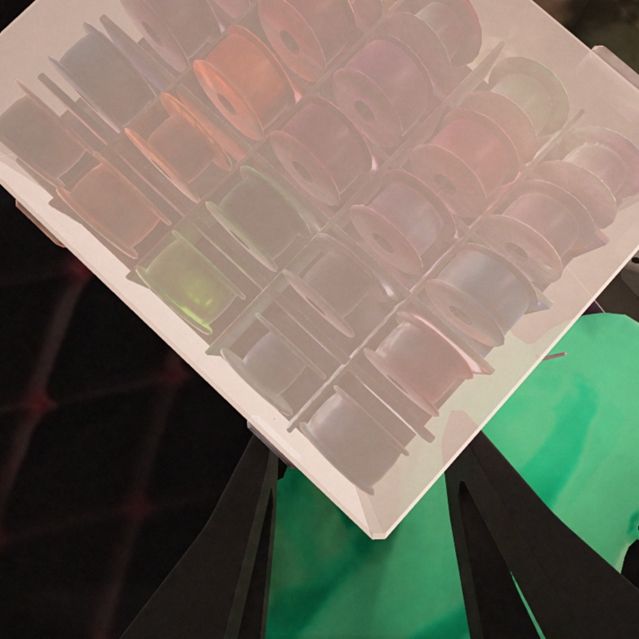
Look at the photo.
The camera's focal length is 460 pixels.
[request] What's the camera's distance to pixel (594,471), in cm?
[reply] About 14.1 cm from the camera.
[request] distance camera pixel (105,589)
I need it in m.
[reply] I'd estimate 0.149 m.
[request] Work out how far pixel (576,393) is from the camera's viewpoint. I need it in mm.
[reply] I'd estimate 146 mm.
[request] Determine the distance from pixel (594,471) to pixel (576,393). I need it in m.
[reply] Looks like 0.024 m.
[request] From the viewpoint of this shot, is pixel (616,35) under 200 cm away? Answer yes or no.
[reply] Yes.
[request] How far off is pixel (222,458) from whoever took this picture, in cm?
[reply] I'd say 15.4 cm.
